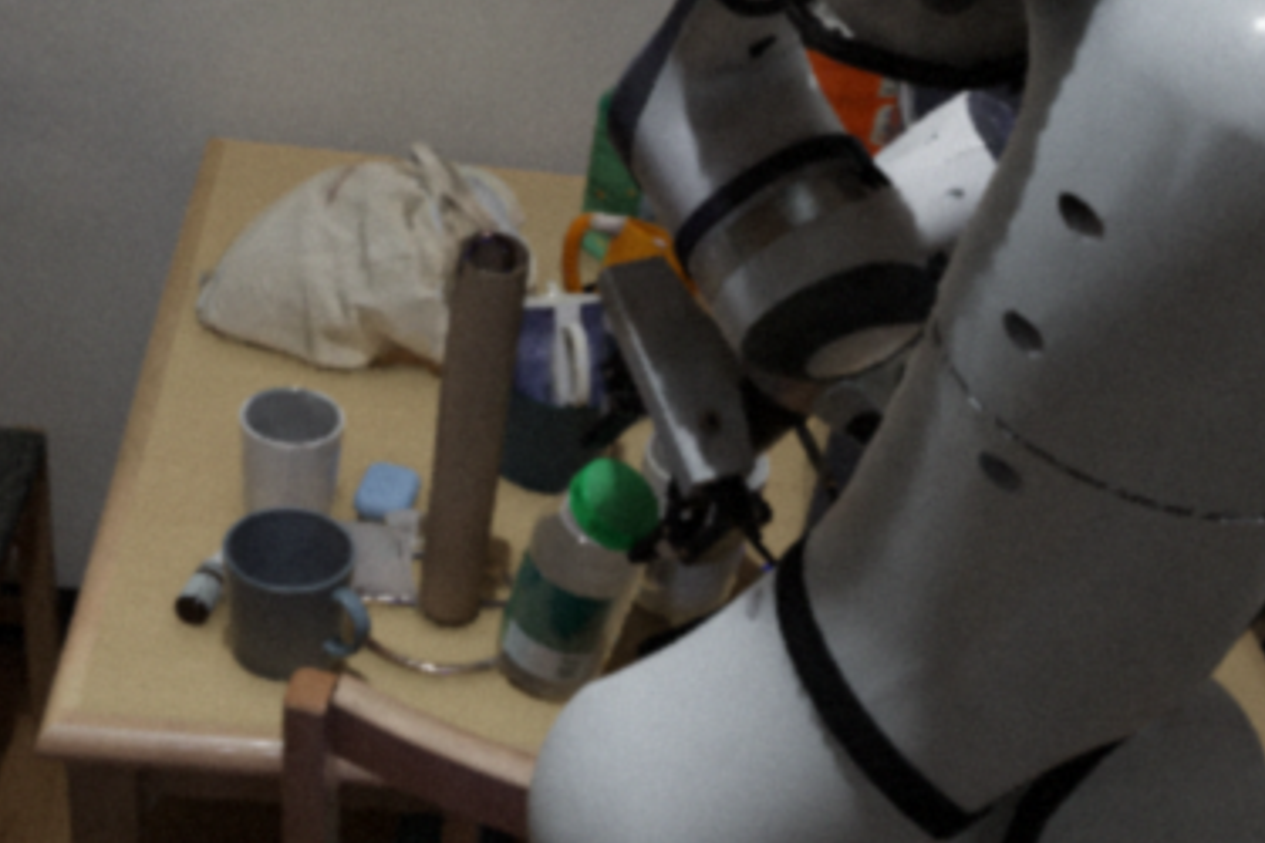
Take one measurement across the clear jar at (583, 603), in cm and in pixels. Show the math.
Actual size ≈ 7.6 cm
Opposite edges: (516, 576), (623, 619)
Size in the image = √((623 - 516)² + (619 - 576)²) = 115 px
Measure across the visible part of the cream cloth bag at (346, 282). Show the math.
Actual size ≈ 20.8 cm
Opposite edges: (310, 364), (402, 158)
Size in the image = √((402 - 310)² + (364 - 158)²) = 226 px
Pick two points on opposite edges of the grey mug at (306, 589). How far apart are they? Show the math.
Actual size ≈ 8.2 cm
Opposite edges: (226, 600), (350, 584)
Size in the image = √((350 - 226)² + (600 - 584)²) = 125 px
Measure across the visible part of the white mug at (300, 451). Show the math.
Actual size ≈ 7.3 cm
Opposite edges: (240, 451), (340, 451)
Size in the image = 340 - 240 = 100 px
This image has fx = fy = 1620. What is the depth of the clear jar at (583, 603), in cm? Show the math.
Distance from the camera = focal length · actual size / size in the image = 1620 · 7.6 / 115 = 107.1 cm
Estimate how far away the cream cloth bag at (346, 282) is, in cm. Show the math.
Distance from the camera = focal length · actual size / size in the image = 1620 · 20.8 / 226 = 149.1 cm
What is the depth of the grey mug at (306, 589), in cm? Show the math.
Distance from the camera = focal length · actual size / size in the image = 1620 · 8.2 / 125 = 106.3 cm
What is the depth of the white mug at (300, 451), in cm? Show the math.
Distance from the camera = focal length · actual size / size in the image = 1620 · 7.3 / 100 = 118.3 cm
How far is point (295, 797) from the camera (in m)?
1.020
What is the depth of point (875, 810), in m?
0.456
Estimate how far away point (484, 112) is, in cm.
171.8
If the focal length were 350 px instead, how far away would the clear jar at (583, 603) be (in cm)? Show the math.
Distance from the camera = focal length · actual size / size in the image = 350 · 7.6 / 115 = 23.1 cm
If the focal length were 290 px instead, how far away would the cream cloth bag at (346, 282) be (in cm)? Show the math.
Distance from the camera = focal length · actual size / size in the image = 290 · 20.8 / 226 = 26.7 cm
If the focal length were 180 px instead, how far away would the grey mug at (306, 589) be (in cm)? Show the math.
Distance from the camera = focal length · actual size / size in the image = 180 · 8.2 / 125 = 11.8 cm
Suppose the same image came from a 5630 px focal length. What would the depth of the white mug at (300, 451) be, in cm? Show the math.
Distance from the camera = focal length · actual size / size in the image = 5630 · 7.3 / 100 = 411.0 cm
